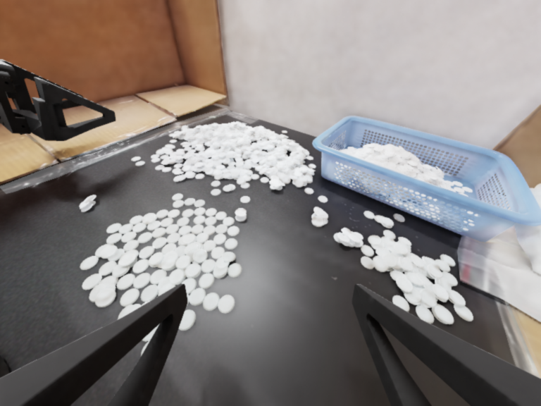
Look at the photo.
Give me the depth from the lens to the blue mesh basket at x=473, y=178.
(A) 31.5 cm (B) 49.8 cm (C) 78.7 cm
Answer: (A)
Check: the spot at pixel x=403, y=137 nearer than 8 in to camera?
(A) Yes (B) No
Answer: (B)
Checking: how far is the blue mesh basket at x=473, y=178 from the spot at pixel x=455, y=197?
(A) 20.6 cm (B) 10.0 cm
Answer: (A)
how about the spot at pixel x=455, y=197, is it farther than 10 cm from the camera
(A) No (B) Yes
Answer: (B)
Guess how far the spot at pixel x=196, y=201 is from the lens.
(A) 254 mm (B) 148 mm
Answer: (A)
